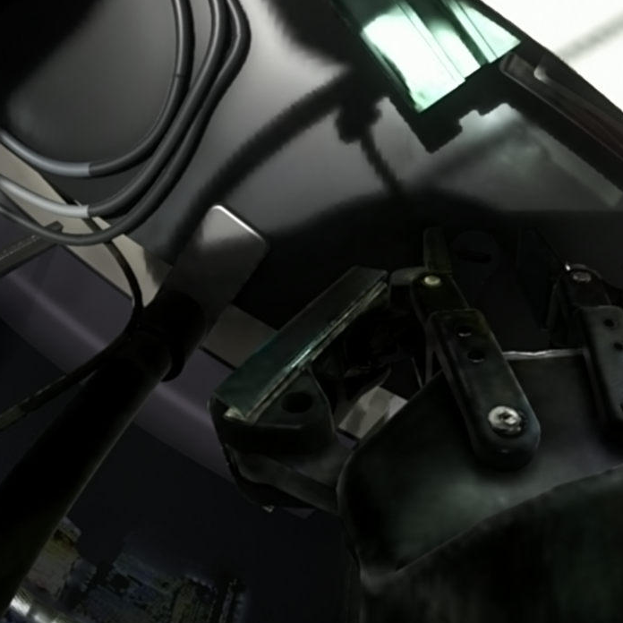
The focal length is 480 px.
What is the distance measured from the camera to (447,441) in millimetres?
80

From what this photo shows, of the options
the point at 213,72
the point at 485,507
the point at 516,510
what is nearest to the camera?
the point at 516,510

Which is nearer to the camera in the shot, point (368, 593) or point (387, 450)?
point (368, 593)

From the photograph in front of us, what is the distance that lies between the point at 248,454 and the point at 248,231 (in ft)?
0.357

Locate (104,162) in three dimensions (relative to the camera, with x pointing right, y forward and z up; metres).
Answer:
(-0.088, 0.180, 0.058)

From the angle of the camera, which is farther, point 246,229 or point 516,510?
point 246,229

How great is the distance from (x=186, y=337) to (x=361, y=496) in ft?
0.406

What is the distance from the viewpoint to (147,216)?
0.634 ft

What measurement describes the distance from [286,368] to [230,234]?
0.103m

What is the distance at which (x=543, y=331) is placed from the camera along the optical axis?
0.620 feet

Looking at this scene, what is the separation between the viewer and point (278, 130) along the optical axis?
169 mm

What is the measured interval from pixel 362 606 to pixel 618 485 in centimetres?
3.9

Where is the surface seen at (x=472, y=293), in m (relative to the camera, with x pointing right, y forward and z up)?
(0.064, 0.184, 0.007)

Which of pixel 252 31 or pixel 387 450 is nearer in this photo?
pixel 387 450

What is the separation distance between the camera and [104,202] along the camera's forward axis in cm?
18.1

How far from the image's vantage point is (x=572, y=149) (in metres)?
0.154

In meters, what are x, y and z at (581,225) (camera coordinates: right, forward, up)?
(0.107, 0.166, 0.033)

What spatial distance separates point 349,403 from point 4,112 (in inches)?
8.00

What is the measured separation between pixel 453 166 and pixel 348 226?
1.82 inches

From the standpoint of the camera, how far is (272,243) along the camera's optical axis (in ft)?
0.622

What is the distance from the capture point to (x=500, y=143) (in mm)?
158

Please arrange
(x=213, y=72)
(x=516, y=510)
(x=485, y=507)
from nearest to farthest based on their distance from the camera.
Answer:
1. (x=516, y=510)
2. (x=485, y=507)
3. (x=213, y=72)

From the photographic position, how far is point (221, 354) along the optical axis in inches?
54.01
